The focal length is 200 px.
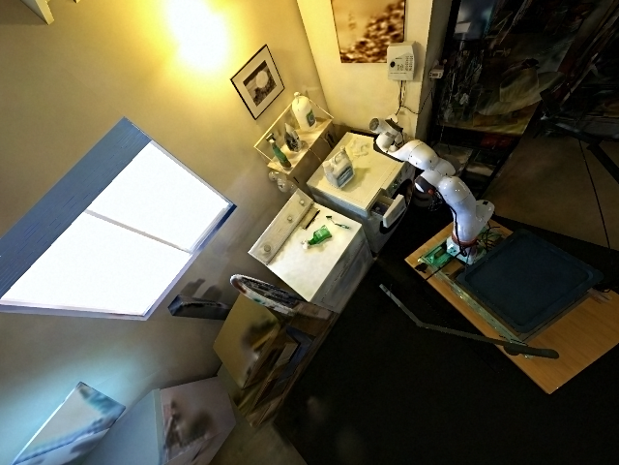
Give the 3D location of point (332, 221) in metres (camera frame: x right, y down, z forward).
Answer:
(0.192, -0.094, 1.669)

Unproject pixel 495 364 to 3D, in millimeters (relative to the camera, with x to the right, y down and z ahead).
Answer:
(1446, 1026, 1535)

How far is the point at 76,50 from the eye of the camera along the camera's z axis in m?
0.825

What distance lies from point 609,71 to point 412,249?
82.71 inches

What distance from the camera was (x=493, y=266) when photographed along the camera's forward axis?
1.143 metres

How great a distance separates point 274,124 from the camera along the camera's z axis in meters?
1.612

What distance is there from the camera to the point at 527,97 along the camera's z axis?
1297 mm

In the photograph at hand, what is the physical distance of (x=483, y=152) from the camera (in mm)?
2106

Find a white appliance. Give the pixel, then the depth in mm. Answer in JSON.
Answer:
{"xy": [335, 294], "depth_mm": 1809}

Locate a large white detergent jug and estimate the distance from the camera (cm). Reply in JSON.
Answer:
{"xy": [342, 168], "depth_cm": 154.7}

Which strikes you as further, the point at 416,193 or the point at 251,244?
the point at 416,193

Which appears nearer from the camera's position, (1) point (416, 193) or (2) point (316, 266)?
(2) point (316, 266)

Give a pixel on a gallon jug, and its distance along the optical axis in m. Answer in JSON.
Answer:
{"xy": [307, 111], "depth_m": 1.608}

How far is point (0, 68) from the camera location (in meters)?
0.724

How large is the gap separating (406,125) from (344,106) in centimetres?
60.6

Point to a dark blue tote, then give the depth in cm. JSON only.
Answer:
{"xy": [523, 297], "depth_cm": 104.1}

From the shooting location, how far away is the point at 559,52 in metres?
1.601

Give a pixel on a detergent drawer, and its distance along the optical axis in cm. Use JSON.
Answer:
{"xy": [394, 209], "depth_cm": 145.6}

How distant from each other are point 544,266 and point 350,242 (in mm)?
1056

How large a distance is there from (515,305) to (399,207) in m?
0.834

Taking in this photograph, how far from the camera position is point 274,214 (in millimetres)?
2067

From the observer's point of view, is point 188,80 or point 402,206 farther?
point 402,206
